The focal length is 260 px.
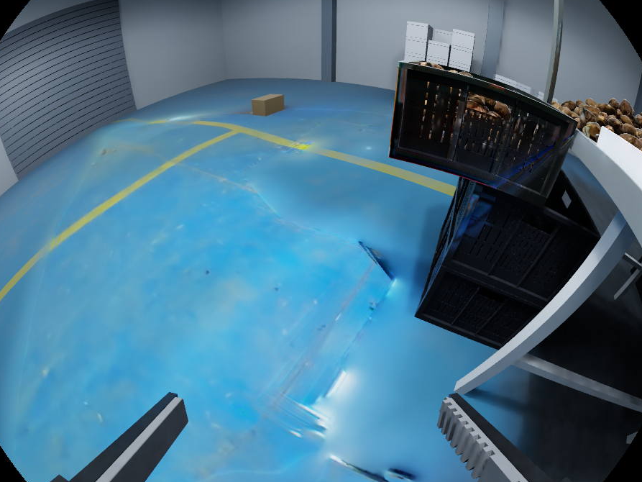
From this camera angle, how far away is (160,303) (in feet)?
2.992

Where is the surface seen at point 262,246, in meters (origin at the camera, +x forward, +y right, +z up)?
(1.168, -0.272, -0.025)

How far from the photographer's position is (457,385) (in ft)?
2.216

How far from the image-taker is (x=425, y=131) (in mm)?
487

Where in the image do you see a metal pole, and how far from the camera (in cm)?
[553,75], 37.9 cm

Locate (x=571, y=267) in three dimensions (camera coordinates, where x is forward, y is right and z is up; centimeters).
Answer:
(46.6, 68.9, -7.1)

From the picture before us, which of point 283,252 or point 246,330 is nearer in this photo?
point 246,330

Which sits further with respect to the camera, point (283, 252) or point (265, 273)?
point (283, 252)

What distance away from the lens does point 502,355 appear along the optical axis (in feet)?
1.588

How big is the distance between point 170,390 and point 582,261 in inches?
50.95

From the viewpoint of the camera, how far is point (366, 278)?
1038 mm

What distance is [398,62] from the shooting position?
1.335ft

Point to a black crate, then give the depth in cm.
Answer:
(410, 96), 45.4 cm

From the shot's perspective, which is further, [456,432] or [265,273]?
[265,273]

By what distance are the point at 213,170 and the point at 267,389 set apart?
155.7 cm

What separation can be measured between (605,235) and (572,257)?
302 mm

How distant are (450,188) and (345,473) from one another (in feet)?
5.536

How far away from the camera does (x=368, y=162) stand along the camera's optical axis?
182.1 centimetres

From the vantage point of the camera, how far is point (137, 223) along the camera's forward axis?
129.8cm
